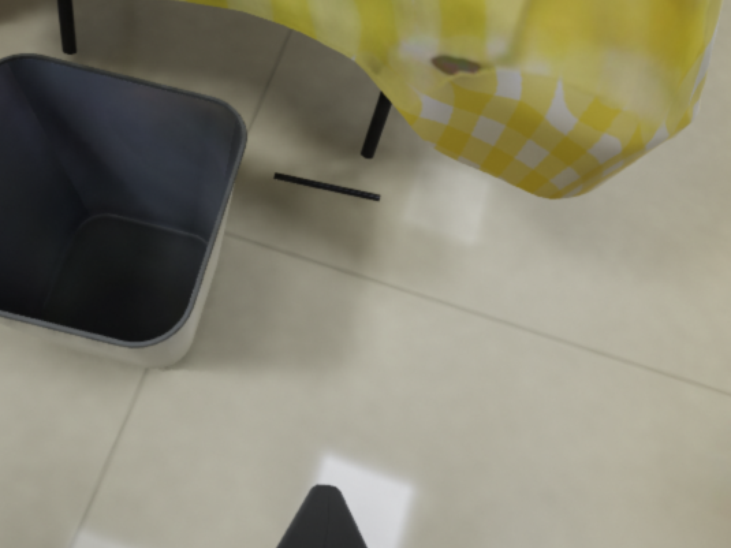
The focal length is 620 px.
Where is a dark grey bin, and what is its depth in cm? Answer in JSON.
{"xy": [6, 209], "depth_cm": 59.9}
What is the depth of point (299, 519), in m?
0.09
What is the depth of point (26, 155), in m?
0.61
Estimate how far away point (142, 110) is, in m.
0.57
